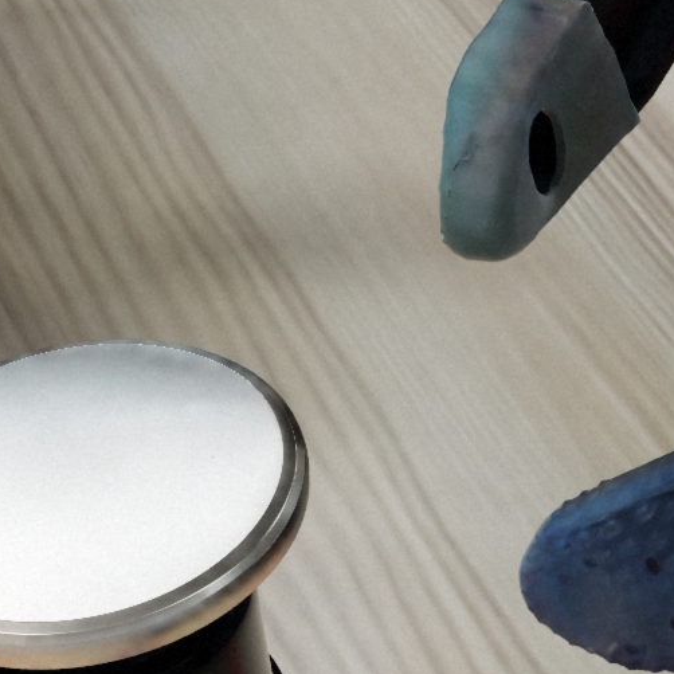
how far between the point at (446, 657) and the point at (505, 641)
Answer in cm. 1.1cm
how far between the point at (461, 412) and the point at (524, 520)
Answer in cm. 3.1cm
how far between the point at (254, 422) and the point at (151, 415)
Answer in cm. 1.2cm
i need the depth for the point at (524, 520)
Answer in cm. 52.8cm
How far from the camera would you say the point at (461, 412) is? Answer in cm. 55.1cm
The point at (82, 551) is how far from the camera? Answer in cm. 31.2cm
